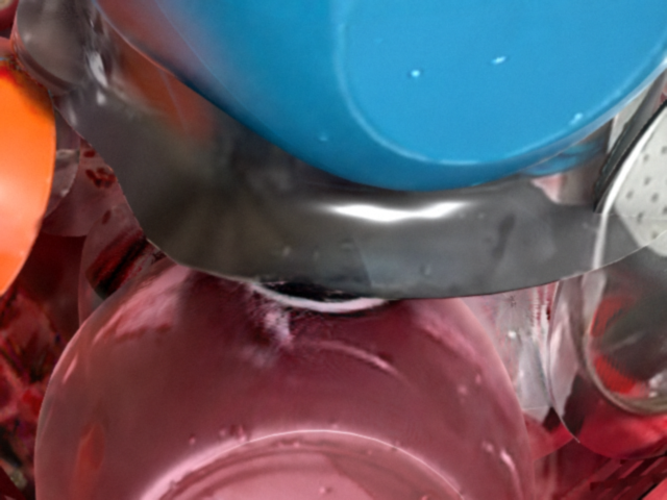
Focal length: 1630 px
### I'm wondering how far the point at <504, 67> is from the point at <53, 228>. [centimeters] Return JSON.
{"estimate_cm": 29}

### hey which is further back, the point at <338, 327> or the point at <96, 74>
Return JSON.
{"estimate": "point at <96, 74>"}

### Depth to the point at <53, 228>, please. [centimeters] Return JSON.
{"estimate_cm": 72}

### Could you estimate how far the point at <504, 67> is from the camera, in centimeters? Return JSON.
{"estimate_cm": 49}

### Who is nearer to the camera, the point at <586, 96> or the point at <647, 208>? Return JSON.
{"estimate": "point at <586, 96>"}

